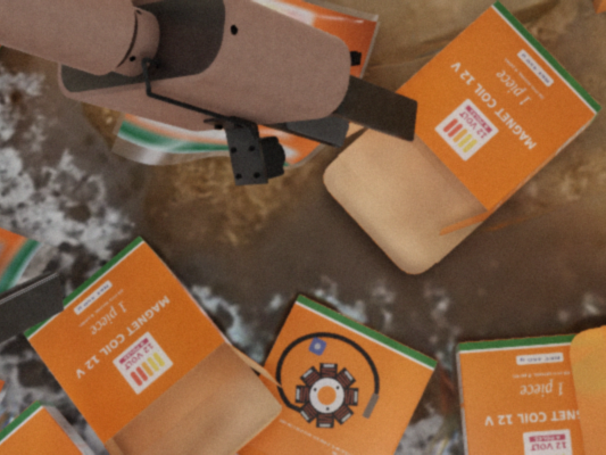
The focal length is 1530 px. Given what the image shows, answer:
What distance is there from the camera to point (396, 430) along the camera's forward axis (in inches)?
40.38

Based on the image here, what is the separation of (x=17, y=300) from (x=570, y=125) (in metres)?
0.424

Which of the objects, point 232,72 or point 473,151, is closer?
point 232,72

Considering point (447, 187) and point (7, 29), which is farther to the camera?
point (447, 187)

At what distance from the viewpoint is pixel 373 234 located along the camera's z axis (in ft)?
3.545

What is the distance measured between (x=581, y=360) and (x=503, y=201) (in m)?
0.126

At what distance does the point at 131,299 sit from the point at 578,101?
1.094 feet

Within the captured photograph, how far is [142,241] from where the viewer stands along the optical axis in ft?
3.452

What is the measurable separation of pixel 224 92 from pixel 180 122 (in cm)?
10.1

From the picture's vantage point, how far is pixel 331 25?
1.086m

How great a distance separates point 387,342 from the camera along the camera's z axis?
103.4cm

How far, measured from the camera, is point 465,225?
1.079 metres

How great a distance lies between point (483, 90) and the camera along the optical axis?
1.055 m

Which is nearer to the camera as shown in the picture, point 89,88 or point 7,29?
point 7,29

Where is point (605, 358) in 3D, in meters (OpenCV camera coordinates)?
(0.202, 0.088, 1.023)

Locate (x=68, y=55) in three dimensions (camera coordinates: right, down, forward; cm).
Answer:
(-12.3, -9.1, 80.4)

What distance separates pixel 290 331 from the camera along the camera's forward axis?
1038 mm
